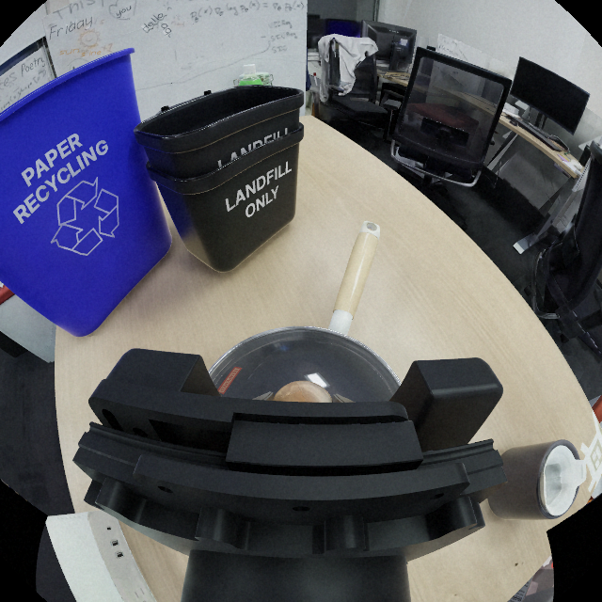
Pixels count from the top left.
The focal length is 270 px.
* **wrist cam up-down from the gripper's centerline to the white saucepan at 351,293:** 1 centimeter up
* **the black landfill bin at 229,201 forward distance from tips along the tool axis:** 18 centimeters
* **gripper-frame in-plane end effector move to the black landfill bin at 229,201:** 8 centimeters to the left and 9 centimeters up
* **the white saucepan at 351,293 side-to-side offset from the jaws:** 4 centimeters to the right
